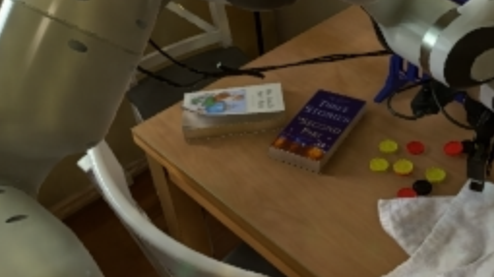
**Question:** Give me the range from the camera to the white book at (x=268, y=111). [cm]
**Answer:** 114.1 centimetres

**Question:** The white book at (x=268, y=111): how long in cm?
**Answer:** 19.9 centimetres

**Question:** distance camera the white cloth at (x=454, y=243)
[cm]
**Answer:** 91.5 centimetres

